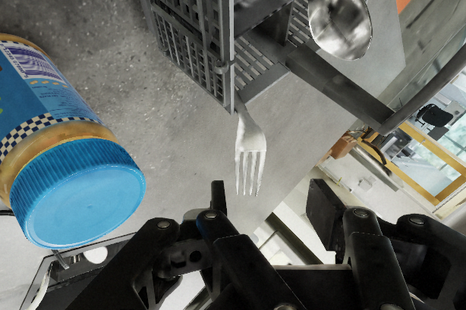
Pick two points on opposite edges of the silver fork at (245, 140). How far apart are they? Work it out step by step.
Physical size ≈ 2.2 cm
Edge pixels: (235, 141), (265, 140)
Size in pixels = √((265 − 235)² + (141 − 140)²) = 30 px
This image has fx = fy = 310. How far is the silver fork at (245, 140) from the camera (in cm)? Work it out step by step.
Distance from the camera = focal length × physical size ÷ size in pixels = 310 × 2.2 ÷ 30 = 22.7 cm
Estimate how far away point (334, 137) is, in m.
1.076
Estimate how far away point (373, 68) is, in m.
0.795
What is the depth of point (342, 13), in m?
0.199
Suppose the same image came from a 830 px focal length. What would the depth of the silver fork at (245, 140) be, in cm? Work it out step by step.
Distance from the camera = focal length × physical size ÷ size in pixels = 830 × 2.2 ÷ 30 = 60.9 cm
